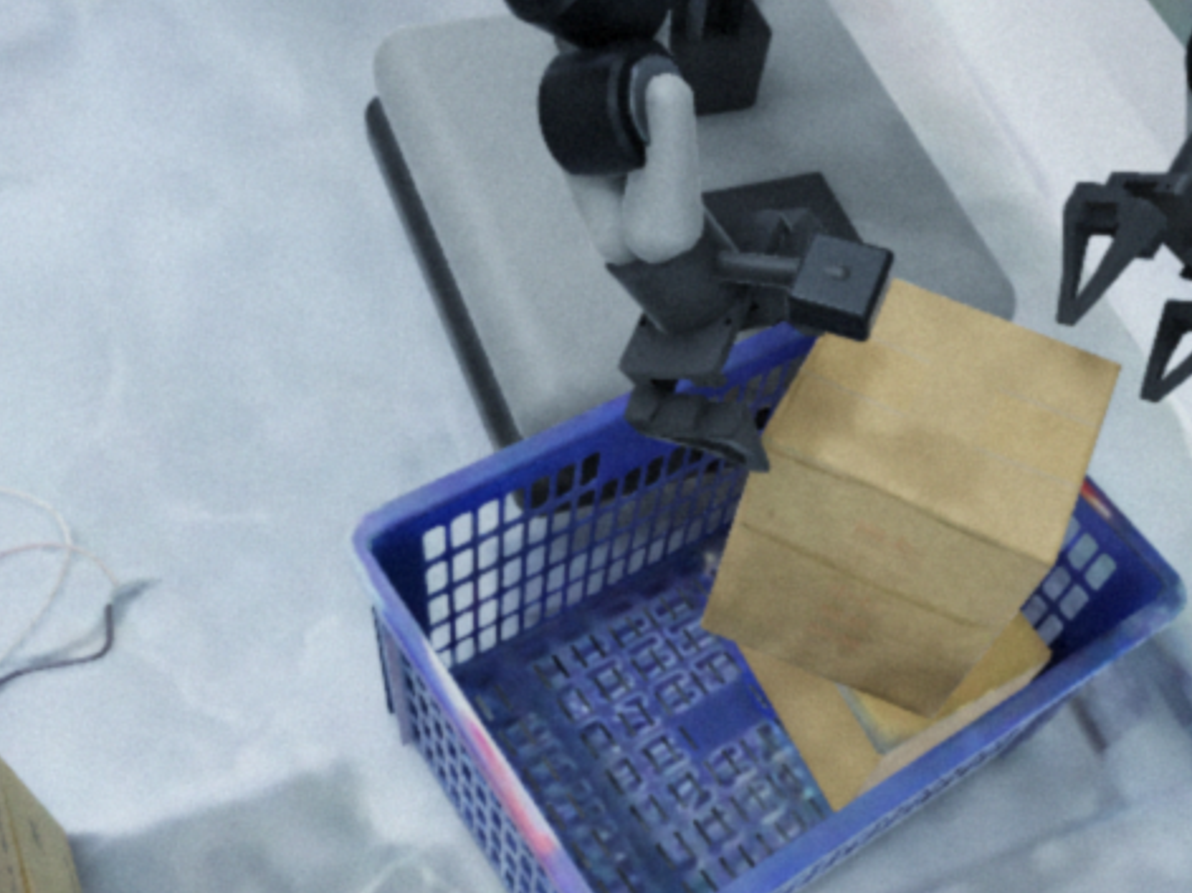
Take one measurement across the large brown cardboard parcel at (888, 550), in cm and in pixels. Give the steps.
True span ≈ 28.5 cm
Endpoints: (838, 683), (980, 311)
Apparent span = √((980 − 838)² + (683 − 311)²) = 398 px
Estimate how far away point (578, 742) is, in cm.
104.1
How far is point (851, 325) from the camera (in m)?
0.593
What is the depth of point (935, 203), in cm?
115.5
